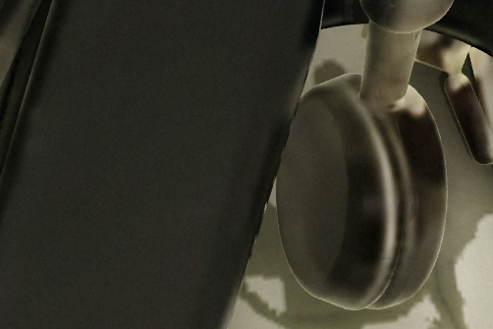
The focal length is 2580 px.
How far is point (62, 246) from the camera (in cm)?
63.3
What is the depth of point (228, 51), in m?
0.643
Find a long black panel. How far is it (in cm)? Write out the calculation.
Location: (136, 64)
Edges: (23, 98), (276, 173)
Size in pixels = sqrt((276 - 23)^2 + (173 - 98)^2) = 264 px
True size: about 6.7 cm
Depth = focal length * true size / size in pixels = 2580 * 6.7 / 264 = 65.5 cm
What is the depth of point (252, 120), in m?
0.638
